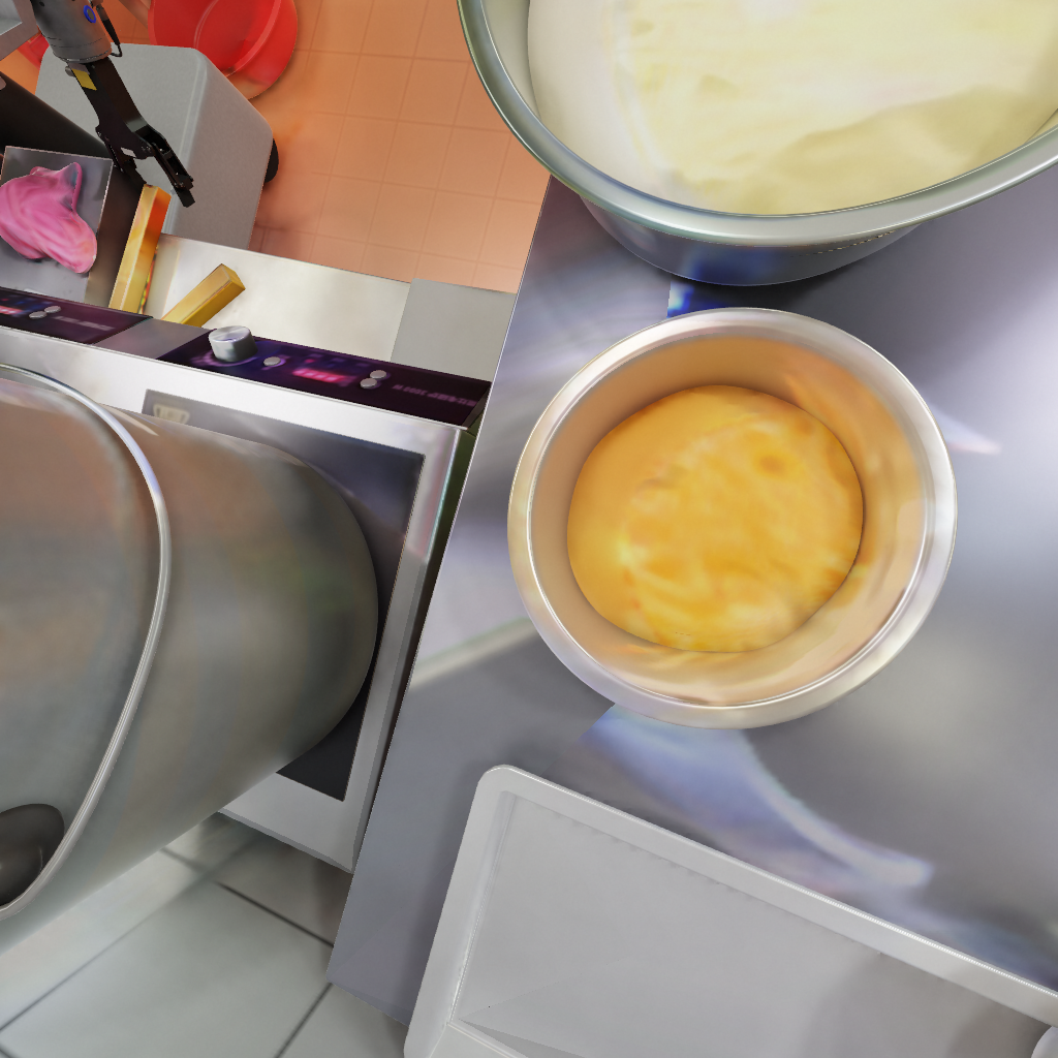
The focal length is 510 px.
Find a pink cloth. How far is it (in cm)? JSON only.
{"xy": [32, 225], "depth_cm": 66.9}
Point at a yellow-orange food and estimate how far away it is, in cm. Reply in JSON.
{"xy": [737, 515], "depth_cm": 27.7}
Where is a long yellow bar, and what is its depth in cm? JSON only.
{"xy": [225, 289], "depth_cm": 66.4}
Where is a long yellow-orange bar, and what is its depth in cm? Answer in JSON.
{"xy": [134, 263], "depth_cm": 69.9}
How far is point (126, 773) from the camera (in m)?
0.22
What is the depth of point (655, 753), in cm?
32.4
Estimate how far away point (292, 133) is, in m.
1.31
